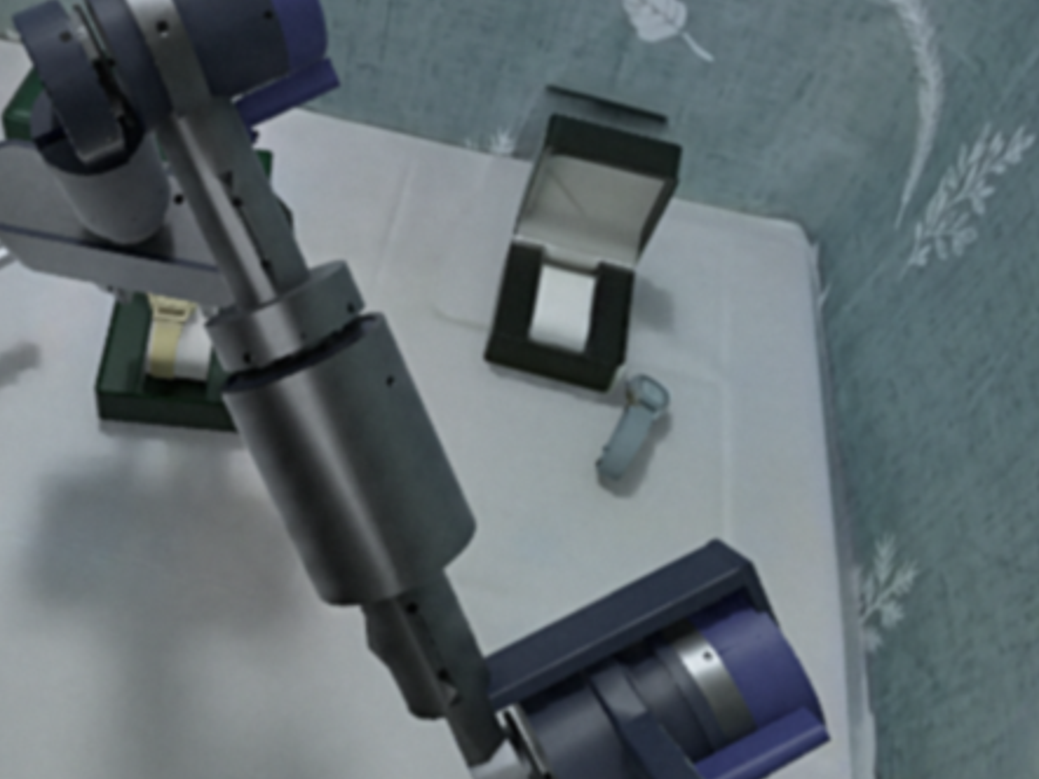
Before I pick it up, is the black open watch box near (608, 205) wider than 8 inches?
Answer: No.
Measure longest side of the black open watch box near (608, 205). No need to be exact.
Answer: Approximately 8 inches.
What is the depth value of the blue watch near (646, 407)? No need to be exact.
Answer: It's about 31 inches away.
